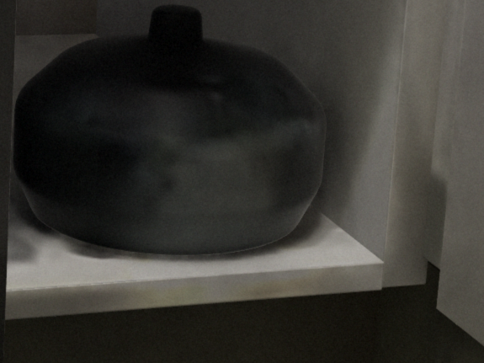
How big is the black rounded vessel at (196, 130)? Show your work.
Actual size ~ 19.8 cm
Edges: (14, 123), (325, 135)
Size in pixels = sqrt((325 - 14)**2 + (135 - 123)**2) = 311 px
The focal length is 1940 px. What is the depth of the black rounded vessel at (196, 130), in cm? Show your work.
Depth = focal length * actual size / size in pixels = 1940 * 19.8 / 311 = 123.5 cm
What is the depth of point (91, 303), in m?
1.160
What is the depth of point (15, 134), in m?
1.253
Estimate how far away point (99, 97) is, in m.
1.200
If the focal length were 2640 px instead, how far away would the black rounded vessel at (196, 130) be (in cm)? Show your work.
Depth = focal length * actual size / size in pixels = 2640 * 19.8 / 311 = 168.1 cm
